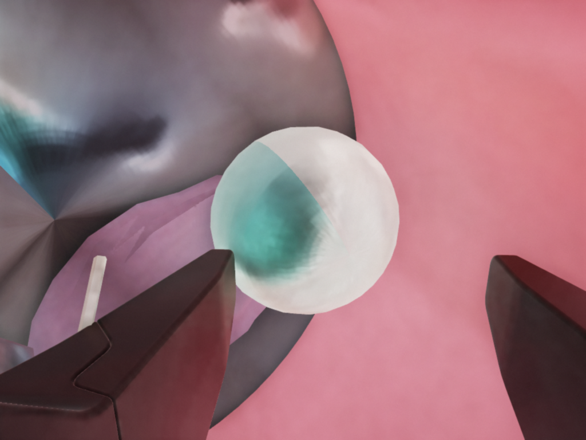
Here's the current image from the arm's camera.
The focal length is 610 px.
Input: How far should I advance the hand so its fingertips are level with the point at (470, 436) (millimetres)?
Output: 7 millimetres.
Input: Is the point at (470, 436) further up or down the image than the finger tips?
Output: Down.
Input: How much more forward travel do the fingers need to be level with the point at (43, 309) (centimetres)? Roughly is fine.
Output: 2 centimetres.
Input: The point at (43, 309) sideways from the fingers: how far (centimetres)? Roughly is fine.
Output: Left 7 centimetres.
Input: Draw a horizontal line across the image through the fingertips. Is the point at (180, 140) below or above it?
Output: Above.
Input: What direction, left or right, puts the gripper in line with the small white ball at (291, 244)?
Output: Left.
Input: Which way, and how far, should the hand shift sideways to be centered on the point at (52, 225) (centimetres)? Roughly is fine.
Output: Left 7 centimetres.
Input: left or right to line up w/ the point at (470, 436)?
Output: Right.
